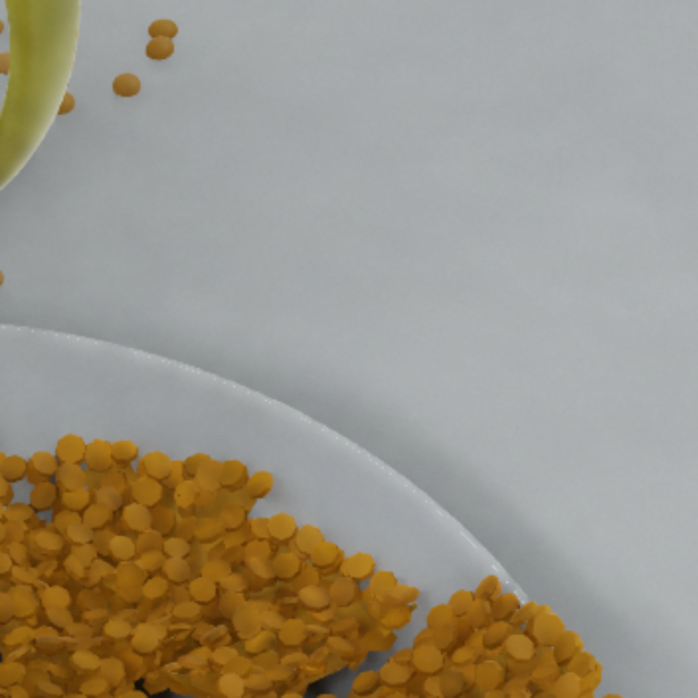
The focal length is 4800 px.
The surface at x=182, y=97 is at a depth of 72 cm.
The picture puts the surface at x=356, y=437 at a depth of 67 cm.
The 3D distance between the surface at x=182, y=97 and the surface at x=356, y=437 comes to 7 cm.
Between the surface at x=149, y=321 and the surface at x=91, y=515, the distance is 5 cm.
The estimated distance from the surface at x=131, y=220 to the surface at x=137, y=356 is 5 cm.
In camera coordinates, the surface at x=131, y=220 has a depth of 70 cm.
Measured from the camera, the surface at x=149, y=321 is 69 cm away.
